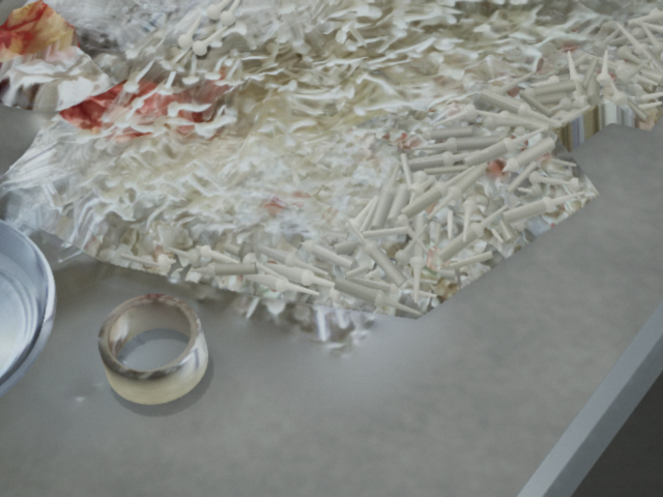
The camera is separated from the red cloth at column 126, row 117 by two hundred forty-two centimetres.
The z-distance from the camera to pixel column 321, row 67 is two hundred forty-two centimetres.
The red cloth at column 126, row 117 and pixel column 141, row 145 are five centimetres apart.
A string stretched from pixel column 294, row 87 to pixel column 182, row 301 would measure twenty-eight centimetres.
